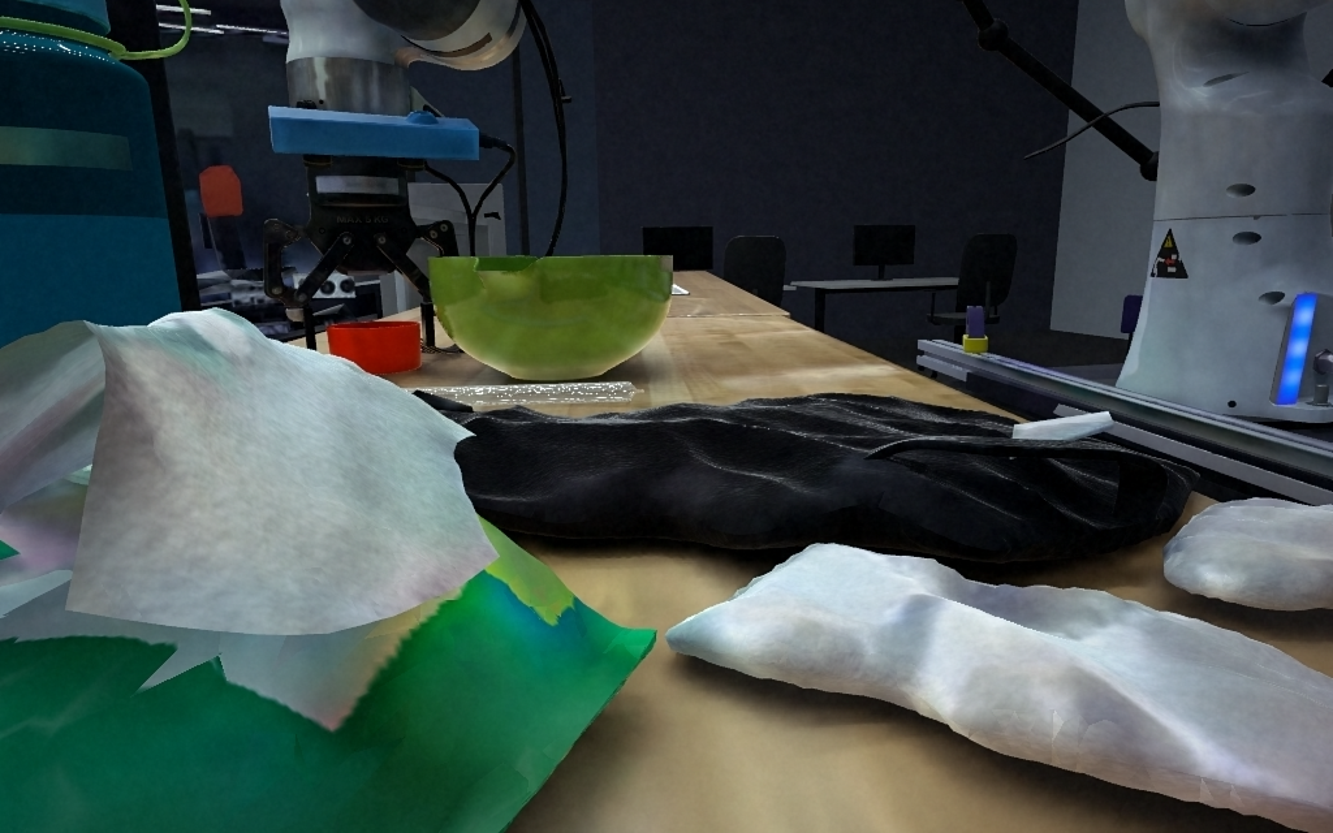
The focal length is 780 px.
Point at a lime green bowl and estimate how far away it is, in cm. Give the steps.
Position in the image: (587, 340)
Endpoints: (437, 318), (666, 317)
Size in the image = sqrt((666 - 437)**2 + (318 - 317)**2) = 229 px
True size ~ 16.4 cm
Depth = focal length * true size / size in the image = 780 * 16.4 / 229 = 55.9 cm
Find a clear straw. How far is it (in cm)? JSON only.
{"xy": [531, 395], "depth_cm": 48.7}
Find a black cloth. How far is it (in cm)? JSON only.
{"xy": [1044, 477], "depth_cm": 25.1}
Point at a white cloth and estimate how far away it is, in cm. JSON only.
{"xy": [1087, 696], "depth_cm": 13.1}
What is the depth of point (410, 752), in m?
0.11
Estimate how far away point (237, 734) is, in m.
0.10
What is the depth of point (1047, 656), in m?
0.14
